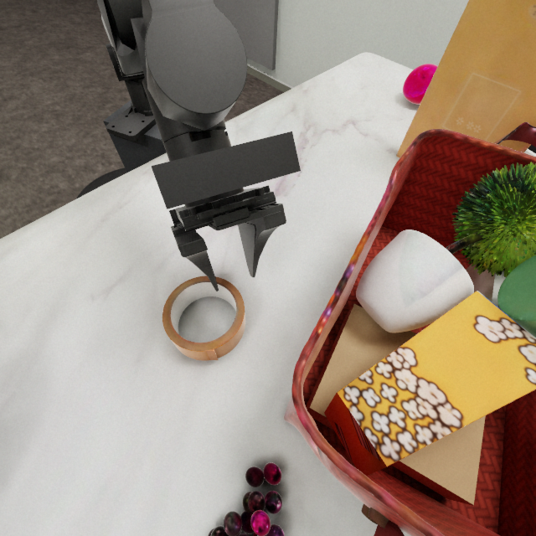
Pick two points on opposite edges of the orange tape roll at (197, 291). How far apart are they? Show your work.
Physical span: about 10.0 cm
Edges: (203, 276), (203, 360)
Span in the image = 360 - 276 = 84 px
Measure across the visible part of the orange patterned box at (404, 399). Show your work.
Physical span: about 17.8 cm
Edges: (339, 438), (524, 329)
Span in the image = sqrt((524 - 339)^2 + (438 - 329)^2) = 215 px
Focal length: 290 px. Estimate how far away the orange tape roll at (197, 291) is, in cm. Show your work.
Depth = focal length * physical span / span in the image = 290 * 10.0 / 84 = 34.5 cm
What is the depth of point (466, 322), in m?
0.248
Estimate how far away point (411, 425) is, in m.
0.201
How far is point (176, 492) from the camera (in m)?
0.280
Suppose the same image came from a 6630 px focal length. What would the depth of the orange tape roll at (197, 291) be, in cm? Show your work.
Depth = focal length * physical span / span in the image = 6630 * 10.0 / 84 = 789.3 cm
